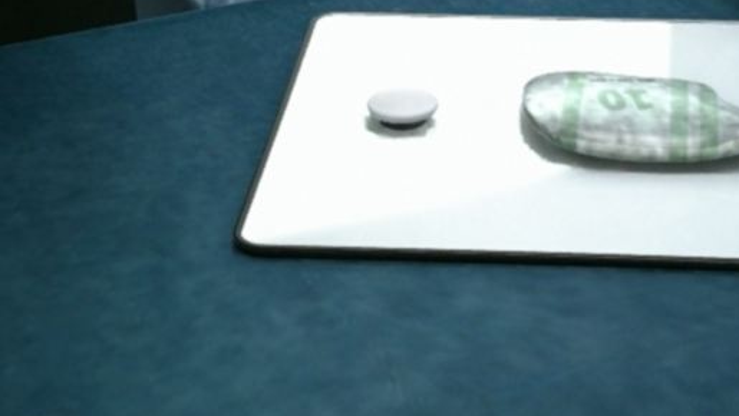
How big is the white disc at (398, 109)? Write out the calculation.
True span ≈ 2.9 cm
Edges: (367, 109), (437, 109)
Apparent span = 437 - 367 = 70 px
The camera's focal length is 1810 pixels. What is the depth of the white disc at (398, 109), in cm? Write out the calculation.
Distance = focal length · true span / apparent span = 1810 · 2.9 / 70 = 75.0 cm
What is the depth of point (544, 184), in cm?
69.9
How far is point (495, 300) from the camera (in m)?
0.629
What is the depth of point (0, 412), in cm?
57.2
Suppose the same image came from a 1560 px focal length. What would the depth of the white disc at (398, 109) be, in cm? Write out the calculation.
Distance = focal length · true span / apparent span = 1560 · 2.9 / 70 = 64.6 cm
